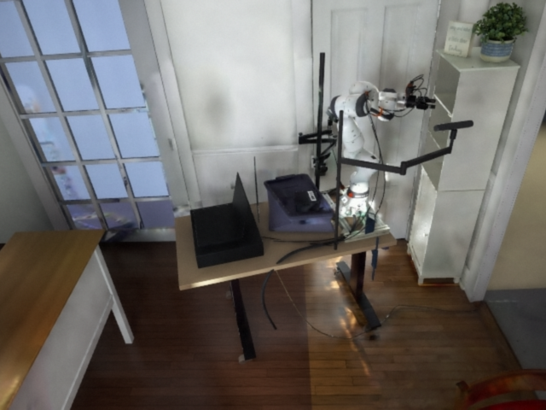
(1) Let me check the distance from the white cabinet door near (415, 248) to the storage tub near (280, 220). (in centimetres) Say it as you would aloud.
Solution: one hundred thirty-one centimetres
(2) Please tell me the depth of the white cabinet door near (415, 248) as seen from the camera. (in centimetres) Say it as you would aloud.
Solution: three hundred eight centimetres
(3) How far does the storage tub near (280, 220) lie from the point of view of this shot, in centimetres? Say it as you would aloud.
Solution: two hundred thirty-three centimetres
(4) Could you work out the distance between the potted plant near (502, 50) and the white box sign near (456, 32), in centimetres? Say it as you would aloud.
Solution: twenty-seven centimetres
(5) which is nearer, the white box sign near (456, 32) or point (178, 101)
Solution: the white box sign near (456, 32)
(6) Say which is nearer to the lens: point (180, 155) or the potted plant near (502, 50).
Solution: the potted plant near (502, 50)
